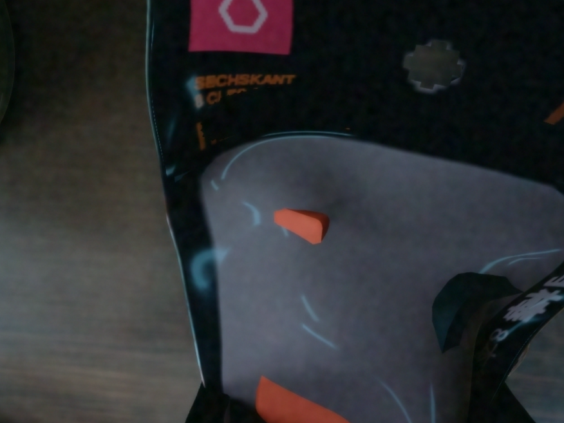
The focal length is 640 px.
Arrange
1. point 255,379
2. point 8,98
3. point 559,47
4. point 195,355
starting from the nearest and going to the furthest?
point 559,47, point 255,379, point 8,98, point 195,355

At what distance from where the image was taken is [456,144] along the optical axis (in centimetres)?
9.5

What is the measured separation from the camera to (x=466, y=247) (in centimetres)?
9.3

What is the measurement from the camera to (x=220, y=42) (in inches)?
3.27

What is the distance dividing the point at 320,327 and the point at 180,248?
0.028 m

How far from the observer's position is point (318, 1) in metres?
0.079

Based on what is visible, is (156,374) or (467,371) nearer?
(467,371)

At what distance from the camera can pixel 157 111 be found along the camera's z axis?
8.8 cm

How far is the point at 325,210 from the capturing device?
0.096 metres

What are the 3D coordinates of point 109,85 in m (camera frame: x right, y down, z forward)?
(-0.036, -0.026, 0.134)

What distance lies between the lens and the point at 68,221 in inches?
5.71

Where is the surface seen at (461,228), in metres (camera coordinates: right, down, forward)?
(0.027, 0.003, 0.094)

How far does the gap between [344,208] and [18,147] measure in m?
0.080

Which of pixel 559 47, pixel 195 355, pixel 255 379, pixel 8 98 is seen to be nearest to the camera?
pixel 559 47

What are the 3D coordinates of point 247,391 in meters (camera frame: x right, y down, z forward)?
(-0.006, 0.030, 0.107)

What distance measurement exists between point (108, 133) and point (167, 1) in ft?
0.205

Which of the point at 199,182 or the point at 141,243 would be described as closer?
the point at 199,182

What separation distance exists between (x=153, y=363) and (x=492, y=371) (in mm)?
88

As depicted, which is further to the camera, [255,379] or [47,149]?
[47,149]

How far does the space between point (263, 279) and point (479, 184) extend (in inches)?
1.43

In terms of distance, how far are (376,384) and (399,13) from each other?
0.051 meters

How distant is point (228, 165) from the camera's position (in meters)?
0.096

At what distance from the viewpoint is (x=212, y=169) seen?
95mm
